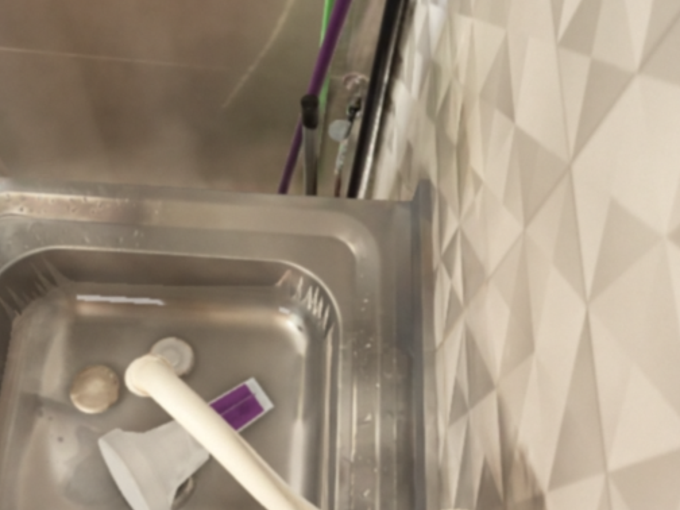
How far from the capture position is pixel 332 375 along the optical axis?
33.68 inches

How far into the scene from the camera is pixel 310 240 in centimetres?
87.1

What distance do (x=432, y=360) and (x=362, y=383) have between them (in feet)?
0.288

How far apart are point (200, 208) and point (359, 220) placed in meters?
0.184

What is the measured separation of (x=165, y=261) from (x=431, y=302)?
0.307m

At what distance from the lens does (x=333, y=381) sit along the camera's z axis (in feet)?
2.756

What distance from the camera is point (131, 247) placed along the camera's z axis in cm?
84.9

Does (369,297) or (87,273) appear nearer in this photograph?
(369,297)

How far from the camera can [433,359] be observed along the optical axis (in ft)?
2.501

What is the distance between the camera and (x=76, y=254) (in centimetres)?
85.4

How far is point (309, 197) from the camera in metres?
0.884

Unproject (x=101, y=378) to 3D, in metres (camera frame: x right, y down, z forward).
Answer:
(-0.283, 0.147, 0.896)

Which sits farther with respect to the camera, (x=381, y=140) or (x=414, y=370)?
(x=381, y=140)

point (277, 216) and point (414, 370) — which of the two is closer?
point (414, 370)

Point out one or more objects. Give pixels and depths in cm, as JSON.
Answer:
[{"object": "purple broom handle", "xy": [317, 81], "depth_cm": 113.3}, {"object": "black-capped pole", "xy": [310, 123], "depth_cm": 97.0}, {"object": "round disc", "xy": [97, 389], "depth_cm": 89.0}]

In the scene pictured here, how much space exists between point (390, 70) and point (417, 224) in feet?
1.016

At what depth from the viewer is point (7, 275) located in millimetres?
839

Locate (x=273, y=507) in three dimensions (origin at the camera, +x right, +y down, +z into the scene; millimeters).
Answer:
(-36, 136, 408)
